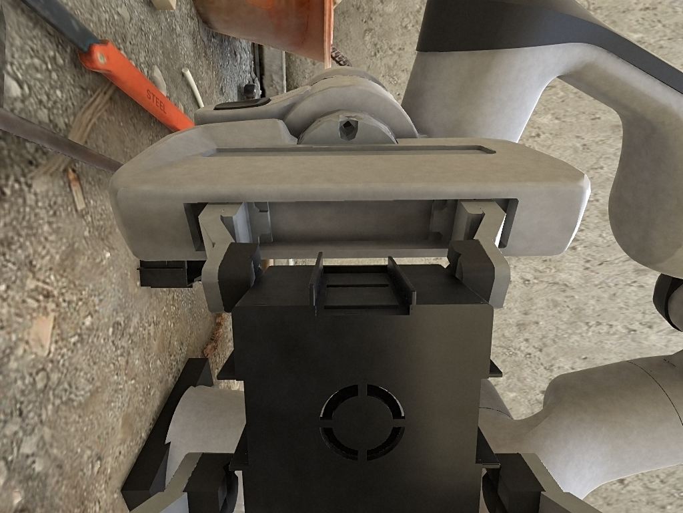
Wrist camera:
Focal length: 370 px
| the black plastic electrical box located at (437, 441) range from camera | 9.8 centimeters |
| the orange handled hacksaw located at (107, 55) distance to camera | 28.5 centimeters |
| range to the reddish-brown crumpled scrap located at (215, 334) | 57.4 centimeters |
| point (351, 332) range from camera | 9.2 centimeters |
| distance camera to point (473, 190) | 14.7 centimeters |
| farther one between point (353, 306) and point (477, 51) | point (477, 51) |
